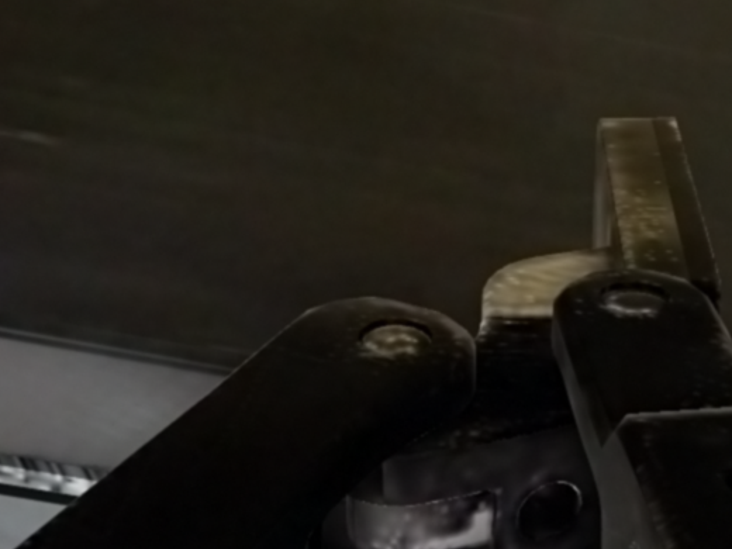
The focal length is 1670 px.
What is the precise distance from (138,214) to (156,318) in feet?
0.059

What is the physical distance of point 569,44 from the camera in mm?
256

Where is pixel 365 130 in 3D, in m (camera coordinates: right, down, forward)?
(0.000, -0.020, 0.235)

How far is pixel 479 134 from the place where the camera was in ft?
0.780

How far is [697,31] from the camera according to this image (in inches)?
10.39

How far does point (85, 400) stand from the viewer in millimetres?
206

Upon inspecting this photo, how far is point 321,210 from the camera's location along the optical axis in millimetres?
220

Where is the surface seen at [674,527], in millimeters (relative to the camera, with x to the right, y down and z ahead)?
(17, 14, 92)

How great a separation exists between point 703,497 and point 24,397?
127 mm

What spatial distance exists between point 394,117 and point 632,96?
38 millimetres

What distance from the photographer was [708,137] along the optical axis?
245 millimetres

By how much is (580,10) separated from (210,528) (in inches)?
6.97

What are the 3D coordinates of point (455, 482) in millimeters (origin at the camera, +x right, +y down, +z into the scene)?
(6, 15, 120)

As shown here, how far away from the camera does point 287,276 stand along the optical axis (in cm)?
21.1

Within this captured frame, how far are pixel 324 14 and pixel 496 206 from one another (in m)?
0.046

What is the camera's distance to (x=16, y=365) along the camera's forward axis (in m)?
0.202

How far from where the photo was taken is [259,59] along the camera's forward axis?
0.242 m
